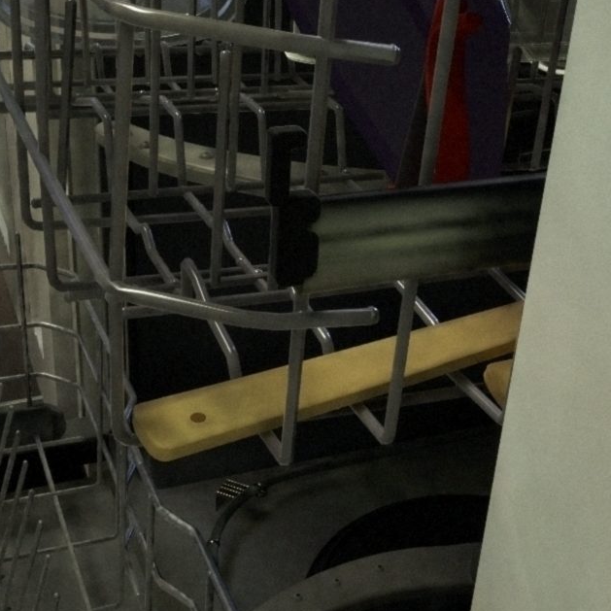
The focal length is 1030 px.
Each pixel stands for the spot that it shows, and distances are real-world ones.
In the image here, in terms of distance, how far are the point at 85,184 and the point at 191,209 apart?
86 mm

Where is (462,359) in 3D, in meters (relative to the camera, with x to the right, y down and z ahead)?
(0.051, 0.018, 0.336)

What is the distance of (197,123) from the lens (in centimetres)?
80.5

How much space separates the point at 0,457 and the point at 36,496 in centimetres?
5.6

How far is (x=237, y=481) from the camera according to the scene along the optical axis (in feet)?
2.98

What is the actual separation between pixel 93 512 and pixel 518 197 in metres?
0.67

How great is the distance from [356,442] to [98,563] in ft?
0.89

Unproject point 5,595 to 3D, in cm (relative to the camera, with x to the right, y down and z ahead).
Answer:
(-18.6, 18.0, 63.8)

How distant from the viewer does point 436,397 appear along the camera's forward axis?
13.26 inches

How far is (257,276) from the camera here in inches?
15.51

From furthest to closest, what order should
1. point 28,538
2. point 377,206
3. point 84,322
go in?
1. point 84,322
2. point 28,538
3. point 377,206

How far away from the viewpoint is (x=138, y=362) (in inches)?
34.80

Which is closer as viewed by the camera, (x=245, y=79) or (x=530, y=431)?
(x=530, y=431)

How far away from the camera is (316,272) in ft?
0.76

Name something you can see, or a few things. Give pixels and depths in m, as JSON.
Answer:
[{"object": "wooden utensil", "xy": [173, 439], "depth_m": 0.289}]

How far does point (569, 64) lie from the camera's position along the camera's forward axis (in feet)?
0.64

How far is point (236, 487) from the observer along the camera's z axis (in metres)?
0.86

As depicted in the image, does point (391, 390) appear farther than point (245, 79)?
No
